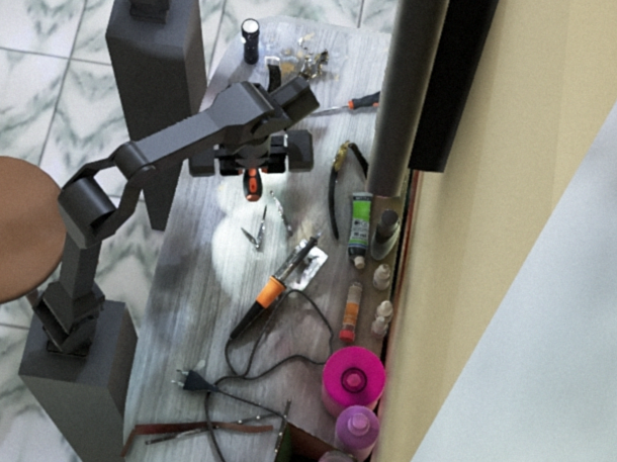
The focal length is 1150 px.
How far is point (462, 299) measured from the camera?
0.847 metres

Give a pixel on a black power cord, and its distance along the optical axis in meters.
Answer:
[190, 382], 1.767 meters

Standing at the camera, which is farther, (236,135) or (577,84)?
(236,135)

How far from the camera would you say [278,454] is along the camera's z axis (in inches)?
63.84

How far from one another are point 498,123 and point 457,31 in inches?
8.04

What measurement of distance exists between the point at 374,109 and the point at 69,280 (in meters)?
0.643

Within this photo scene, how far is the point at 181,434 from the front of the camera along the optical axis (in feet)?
5.743

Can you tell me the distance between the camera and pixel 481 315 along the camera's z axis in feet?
2.364

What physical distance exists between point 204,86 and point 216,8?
781 mm

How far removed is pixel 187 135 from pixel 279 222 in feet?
1.408

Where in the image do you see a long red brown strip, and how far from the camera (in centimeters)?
(148, 429), 175.1 centimeters

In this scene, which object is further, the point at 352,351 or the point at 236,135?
the point at 352,351

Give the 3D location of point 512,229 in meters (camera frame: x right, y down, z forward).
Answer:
(0.115, -0.001, 0.650)

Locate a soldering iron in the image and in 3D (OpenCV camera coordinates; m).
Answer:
(255, 310), at (-0.083, 0.125, 1.805)

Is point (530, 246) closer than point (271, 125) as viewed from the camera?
Yes

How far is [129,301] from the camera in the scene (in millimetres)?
2771

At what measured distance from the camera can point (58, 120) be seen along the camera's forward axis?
295.2cm

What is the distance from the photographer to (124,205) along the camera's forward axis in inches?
57.37

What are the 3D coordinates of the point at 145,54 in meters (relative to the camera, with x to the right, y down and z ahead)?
(-0.294, -0.318, 2.058)

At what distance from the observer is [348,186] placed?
192.0 cm
